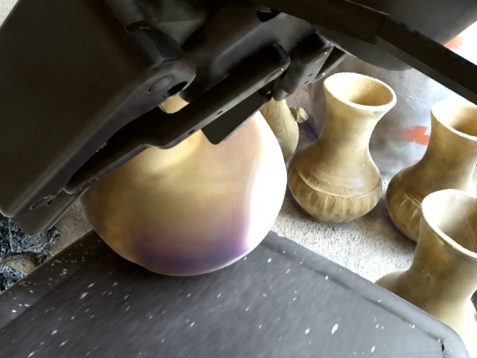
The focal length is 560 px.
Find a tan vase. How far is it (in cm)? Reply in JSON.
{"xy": [331, 178], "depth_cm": 92.0}
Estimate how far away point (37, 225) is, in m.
0.169
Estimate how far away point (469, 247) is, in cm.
70.0
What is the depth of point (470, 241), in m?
0.697
